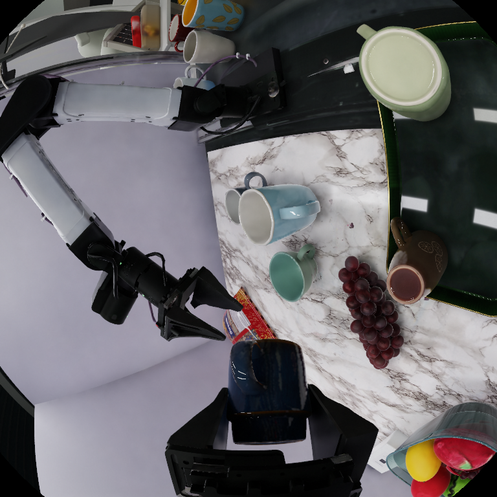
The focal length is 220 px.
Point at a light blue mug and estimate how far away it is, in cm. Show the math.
Position in the image: (265, 222)
Edge pixels: (240, 224), (314, 194)
Size in pixels = √((314 - 240)² + (224 - 194)²) = 80 px
Actual size ≈ 12.4 cm
Distance from the camera = focal length × actual size / size in pixels = 220 × 12.4 / 80 = 34.1 cm
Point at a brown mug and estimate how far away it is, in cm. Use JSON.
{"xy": [418, 280], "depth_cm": 16.0}
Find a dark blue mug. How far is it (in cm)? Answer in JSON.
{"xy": [269, 363], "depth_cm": 14.3}
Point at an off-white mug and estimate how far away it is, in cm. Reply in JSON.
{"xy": [195, 43], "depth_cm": 34.1}
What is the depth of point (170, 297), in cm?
28.4
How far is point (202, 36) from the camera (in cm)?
29.3
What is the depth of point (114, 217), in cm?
55.7
